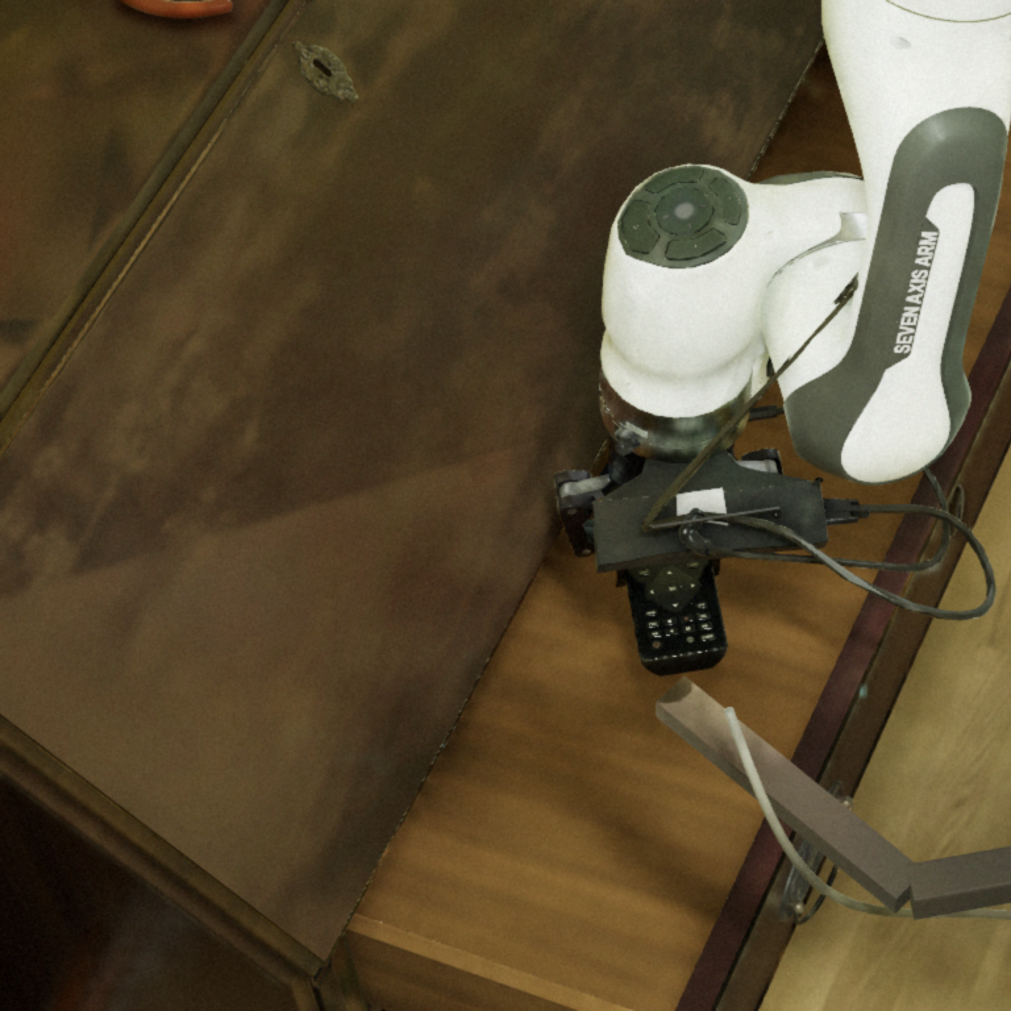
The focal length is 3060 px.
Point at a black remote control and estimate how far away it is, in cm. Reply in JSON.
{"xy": [666, 619], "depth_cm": 189.3}
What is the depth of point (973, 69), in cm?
151.4
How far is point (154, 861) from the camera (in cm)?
175.1
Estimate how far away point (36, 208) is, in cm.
185.3
